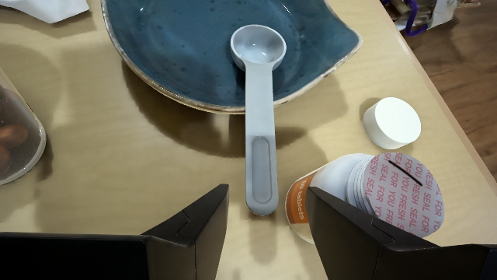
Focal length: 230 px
In the image from the wrist camera, what shift lines the gripper up on the point at (182, 204)? Tell me briefly. Just 2 in to the left and 1 in down.
In the image from the wrist camera, what shift lines the gripper up on the point at (288, 108)? Tell me briefly. Just 1 in to the right and 1 in up.
In the image from the wrist camera, what shift lines the gripper up on the white bottle cap? Tell me briefly. Just 4 in to the right and 0 in up.
In the image from the wrist camera, what shift lines the gripper up on the point at (472, 204)? Tell me briefly. Just 7 in to the right and 2 in down.
I need to know whether the grey spoon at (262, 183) is less than 1.5 in from the hand's fingertips. Yes.
